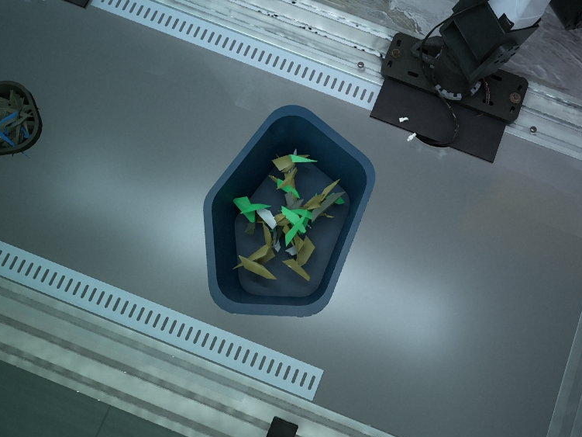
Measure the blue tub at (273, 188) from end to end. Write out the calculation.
Physical size ≈ 24.9 cm
Edge pixels: (242, 315), (318, 117)
Apparent size = √((318 - 242)² + (315 - 117)²) = 212 px
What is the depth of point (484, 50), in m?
0.654
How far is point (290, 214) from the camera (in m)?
0.676
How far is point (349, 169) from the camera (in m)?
0.690
